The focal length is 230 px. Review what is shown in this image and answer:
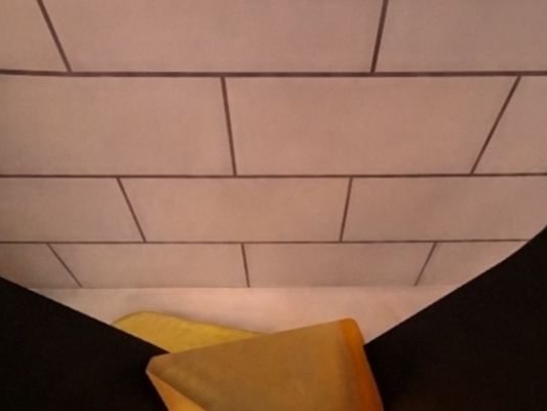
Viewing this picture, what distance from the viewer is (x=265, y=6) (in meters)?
0.066

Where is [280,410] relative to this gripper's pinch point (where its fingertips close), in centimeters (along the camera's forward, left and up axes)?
(-2.4, -0.5, 1.0)

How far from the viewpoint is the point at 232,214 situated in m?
0.107

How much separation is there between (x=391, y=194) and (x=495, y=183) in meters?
0.043

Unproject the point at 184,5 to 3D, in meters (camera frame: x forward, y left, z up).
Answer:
(0.067, 0.025, 0.057)

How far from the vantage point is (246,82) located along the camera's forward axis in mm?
77

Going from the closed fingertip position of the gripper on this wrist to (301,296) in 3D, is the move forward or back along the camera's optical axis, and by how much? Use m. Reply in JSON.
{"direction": "forward", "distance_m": 0.059}

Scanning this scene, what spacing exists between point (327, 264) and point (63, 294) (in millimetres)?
152

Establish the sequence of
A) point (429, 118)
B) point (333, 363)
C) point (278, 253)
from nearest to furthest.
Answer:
point (333, 363)
point (429, 118)
point (278, 253)

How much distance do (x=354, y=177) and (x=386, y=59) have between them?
42 mm

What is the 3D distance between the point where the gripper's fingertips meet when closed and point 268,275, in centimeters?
6.1

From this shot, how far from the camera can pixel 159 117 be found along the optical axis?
0.084 metres

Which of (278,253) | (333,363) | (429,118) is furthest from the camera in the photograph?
(278,253)

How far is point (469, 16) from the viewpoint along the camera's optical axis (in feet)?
0.218

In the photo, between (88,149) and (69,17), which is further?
(88,149)

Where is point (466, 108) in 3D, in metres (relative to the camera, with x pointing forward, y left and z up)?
(0.080, -0.069, 0.035)

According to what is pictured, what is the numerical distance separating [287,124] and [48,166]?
98mm

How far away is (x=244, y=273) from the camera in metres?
0.130

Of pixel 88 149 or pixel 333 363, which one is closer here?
pixel 333 363

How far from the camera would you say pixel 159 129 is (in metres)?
0.086

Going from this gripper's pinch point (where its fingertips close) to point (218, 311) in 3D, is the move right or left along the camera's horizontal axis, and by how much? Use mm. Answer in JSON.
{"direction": "left", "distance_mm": 26}

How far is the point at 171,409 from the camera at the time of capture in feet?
0.203

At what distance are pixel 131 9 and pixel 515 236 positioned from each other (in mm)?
184

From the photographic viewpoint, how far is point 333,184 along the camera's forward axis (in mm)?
98

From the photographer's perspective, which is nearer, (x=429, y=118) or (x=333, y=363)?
(x=333, y=363)

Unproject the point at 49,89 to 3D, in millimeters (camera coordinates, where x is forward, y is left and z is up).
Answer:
(80, 75, 39)

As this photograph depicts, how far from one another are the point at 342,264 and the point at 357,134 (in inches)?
2.81
